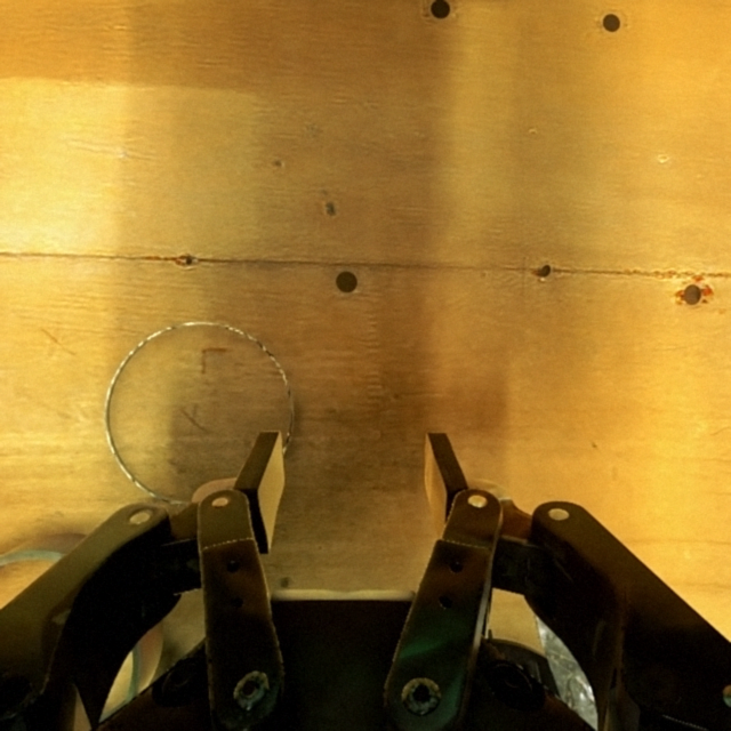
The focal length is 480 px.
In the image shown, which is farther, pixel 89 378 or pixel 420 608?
pixel 89 378

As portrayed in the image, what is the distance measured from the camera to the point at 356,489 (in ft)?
0.69

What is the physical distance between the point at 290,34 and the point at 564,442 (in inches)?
8.67

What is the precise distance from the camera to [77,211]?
20.9 centimetres

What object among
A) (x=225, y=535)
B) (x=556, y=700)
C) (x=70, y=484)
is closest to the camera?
(x=556, y=700)

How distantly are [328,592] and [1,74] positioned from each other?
0.832 ft

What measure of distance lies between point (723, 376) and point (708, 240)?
6.3 centimetres

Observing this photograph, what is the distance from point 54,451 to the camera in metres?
0.20

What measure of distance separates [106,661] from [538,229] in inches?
8.53

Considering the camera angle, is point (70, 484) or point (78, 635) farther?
point (70, 484)

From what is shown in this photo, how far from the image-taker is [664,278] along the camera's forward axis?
22.1 centimetres

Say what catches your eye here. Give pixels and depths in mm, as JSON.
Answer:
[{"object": "thin ring", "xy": [111, 392], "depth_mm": 205}]

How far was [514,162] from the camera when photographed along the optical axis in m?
0.22

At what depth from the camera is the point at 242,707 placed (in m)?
0.07

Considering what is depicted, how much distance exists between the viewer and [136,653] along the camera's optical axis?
180mm

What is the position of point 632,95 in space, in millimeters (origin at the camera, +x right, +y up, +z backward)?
(123, 125, -223)

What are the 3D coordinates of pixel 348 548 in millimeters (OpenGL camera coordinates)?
(-7, -80, -210)

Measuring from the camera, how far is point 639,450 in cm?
21.8
